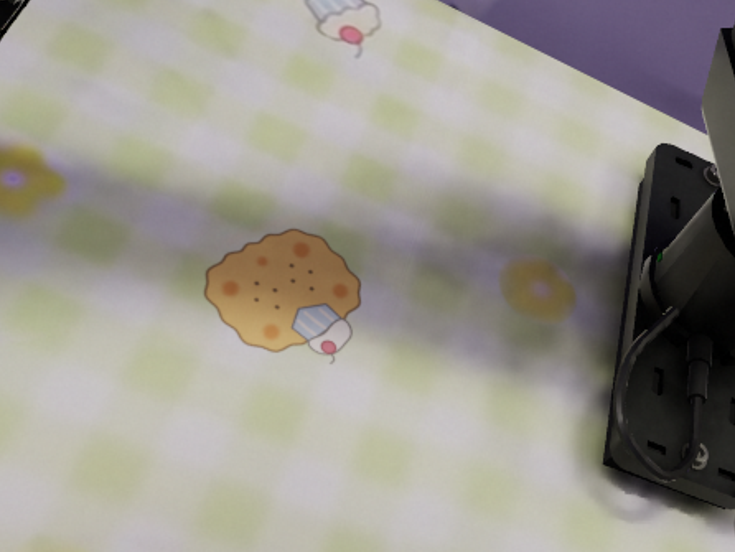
What's the depth of point (4, 294) in this frame? Roughly is fine. Tell me briefly.
Answer:
Somewhere near 0.43 m.
depth of point (603, 295)
Roughly is fine. Tell me briefly.
Answer:
0.51 m.
Point (447, 300) vs point (5, 453), which is nearer the lens? Answer in a sentence.
Answer:
Point (5, 453) is nearer the lens.
How far does the camera sit from point (188, 315)? Roughly is fine. Answer in a sentence.
Answer:
I'd say 0.44 m.
Give me the range from the camera to point (10, 210). Roughly is fine. Tell me briefly.
Answer:
0.45 m.
What depth would a depth sensor at the camera report for point (152, 424)? Roughly is fine. Tell me briefly.
Answer:
Close to 0.41 m.
How far apart are point (10, 210) and point (188, 315) in real space, point to point? Roughly is fine. Tell me briefly.
Answer:
Roughly 0.08 m.
